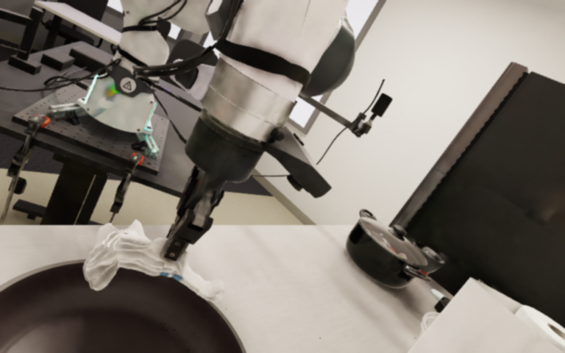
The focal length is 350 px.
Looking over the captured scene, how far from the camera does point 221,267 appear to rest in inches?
28.48

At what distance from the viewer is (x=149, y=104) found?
2.933 ft

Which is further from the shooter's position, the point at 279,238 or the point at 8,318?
the point at 279,238

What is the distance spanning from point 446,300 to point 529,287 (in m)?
0.37

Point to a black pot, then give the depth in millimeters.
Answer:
(361, 242), 1078 millimeters

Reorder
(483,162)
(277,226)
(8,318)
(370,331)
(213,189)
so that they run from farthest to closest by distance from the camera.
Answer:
(483,162)
(277,226)
(370,331)
(8,318)
(213,189)

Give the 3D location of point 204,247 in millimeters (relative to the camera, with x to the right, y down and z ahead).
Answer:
(-166, 152, 755)

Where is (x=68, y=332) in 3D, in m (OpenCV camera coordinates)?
(-0.262, 0.190, 0.432)

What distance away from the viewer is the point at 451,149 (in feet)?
4.77

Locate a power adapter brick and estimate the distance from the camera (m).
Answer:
(64, 60), 1.156 m

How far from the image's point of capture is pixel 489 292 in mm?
545

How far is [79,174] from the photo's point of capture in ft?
2.76

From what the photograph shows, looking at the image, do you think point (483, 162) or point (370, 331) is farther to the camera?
point (483, 162)

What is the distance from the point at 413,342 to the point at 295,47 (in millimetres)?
822

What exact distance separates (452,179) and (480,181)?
10.1 centimetres

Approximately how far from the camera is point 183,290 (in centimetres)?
52.9

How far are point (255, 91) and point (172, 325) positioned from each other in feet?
1.26

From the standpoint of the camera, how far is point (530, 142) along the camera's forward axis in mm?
1297

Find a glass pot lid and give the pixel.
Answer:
(385, 237)

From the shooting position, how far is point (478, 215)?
1.37m
